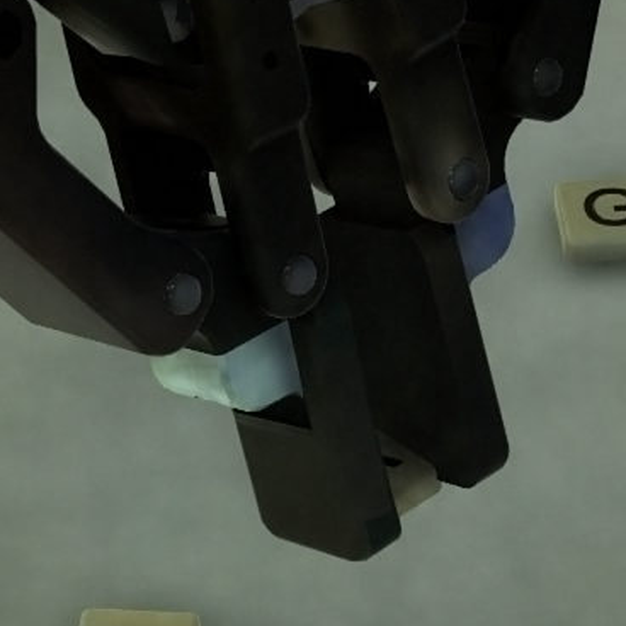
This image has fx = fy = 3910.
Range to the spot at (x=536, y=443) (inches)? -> 26.3
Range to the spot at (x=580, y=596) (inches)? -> 25.1
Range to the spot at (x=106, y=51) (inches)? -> 19.3
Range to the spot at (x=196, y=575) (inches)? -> 25.3
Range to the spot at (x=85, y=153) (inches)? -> 29.0
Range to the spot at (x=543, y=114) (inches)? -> 20.4
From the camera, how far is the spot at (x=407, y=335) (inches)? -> 20.6
